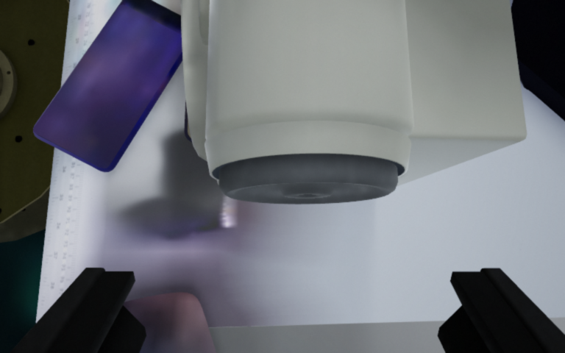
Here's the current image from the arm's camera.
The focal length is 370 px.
Compared with point (121, 331), is point (138, 62) closer to the camera?
Answer:
no
Looking at this photo, is point (546, 65) or point (501, 282) farther from where the picture was taken?
Answer:
The more distant is point (546, 65).
Depth estimate for the phone at (98, 90), please.
Answer:
The camera is 33 cm from the phone at (98, 90).
The phone at (98, 90) is how far from point (121, 331)?
Answer:
That's roughly 30 cm.
How long would a straight line from point (546, 65) to point (501, 282) be?
Answer:
Roughly 37 cm in a straight line.
